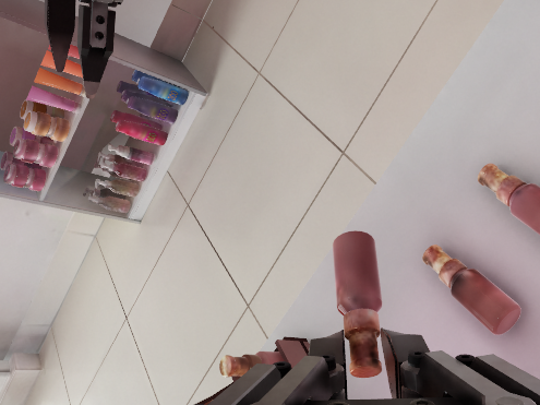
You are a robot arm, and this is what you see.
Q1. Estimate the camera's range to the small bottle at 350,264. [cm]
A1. 23

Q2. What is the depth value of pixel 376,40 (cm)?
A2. 149

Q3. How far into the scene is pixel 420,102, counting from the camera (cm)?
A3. 134

